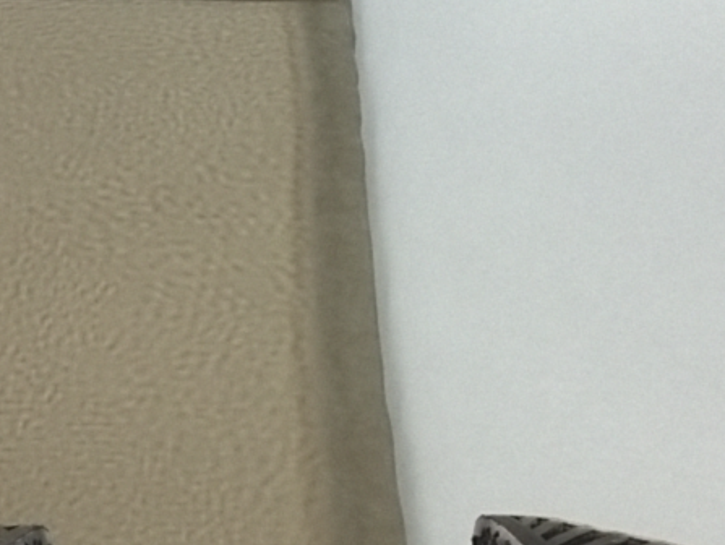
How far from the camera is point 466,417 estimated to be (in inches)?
8.97

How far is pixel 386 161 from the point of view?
281 mm

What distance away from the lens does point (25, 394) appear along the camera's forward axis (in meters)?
0.22

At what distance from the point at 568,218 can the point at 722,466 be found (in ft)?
0.21

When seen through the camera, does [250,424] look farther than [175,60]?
No

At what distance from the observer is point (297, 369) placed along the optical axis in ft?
0.75

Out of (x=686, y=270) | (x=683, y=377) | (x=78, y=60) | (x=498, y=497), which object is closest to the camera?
(x=498, y=497)

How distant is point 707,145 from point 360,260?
0.264 ft

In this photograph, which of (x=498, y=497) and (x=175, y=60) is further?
(x=175, y=60)

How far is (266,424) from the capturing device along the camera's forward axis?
21.9 cm

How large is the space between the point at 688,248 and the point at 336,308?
0.219 feet

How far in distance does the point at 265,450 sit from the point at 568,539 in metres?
0.09

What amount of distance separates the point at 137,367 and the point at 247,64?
0.299ft

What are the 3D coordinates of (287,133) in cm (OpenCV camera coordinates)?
(-1.4, -2.7, 27.9)

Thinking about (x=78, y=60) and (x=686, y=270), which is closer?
(x=686, y=270)

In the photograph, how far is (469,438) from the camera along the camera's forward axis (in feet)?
0.74

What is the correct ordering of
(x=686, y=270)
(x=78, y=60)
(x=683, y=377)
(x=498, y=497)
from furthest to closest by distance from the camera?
(x=78, y=60) > (x=686, y=270) > (x=683, y=377) > (x=498, y=497)

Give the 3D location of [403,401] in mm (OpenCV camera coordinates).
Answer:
(6, 20, 230)

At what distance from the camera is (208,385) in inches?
8.88

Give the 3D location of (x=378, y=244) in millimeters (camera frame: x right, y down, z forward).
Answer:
(3, -5, 261)

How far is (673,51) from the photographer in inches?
12.40

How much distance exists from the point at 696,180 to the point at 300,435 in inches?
4.06

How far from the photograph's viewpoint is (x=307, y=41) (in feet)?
1.00
